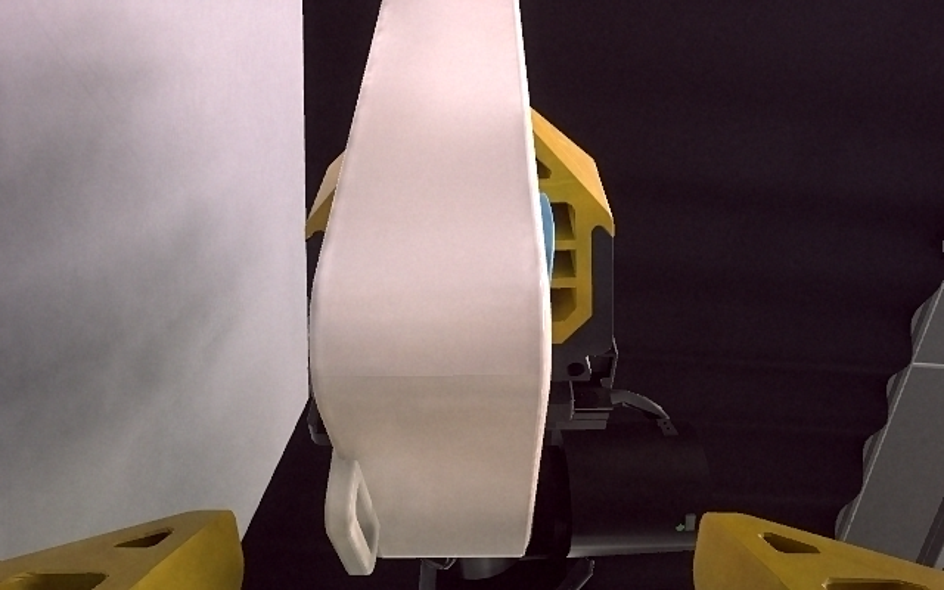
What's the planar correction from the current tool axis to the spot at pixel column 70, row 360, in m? left: 0.145, then down: 0.038
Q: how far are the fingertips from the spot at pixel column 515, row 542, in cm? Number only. 1.4
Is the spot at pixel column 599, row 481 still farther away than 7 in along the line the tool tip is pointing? nope
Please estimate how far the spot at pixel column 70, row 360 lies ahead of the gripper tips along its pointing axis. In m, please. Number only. 0.120
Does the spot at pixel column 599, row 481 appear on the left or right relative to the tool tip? right
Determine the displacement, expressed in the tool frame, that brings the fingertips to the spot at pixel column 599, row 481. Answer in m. right: 0.052, then down: 0.098, then forward: 0.129
